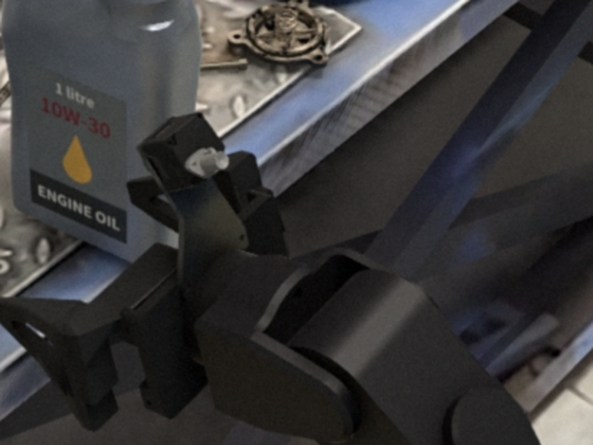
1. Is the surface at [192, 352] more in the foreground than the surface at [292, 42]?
Yes
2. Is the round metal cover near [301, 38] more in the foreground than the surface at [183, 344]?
No
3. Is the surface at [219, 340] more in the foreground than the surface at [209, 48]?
Yes
